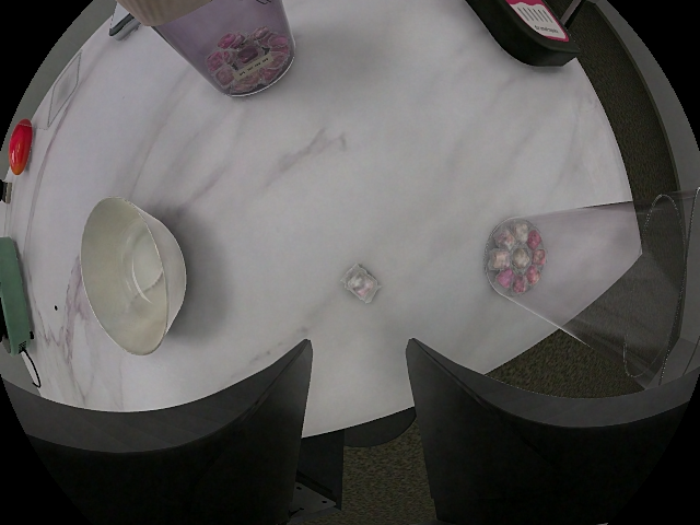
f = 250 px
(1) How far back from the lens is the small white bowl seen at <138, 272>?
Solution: 17.7 cm
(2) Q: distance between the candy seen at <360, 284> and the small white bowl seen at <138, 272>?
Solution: 20.4 cm
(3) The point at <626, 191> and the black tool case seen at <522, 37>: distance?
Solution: 22.0 cm
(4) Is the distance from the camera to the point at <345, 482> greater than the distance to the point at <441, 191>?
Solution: Yep
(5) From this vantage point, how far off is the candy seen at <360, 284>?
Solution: 17.1 cm
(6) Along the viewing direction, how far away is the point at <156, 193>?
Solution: 17.1 cm
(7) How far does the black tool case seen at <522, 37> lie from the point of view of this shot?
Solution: 12.1 cm
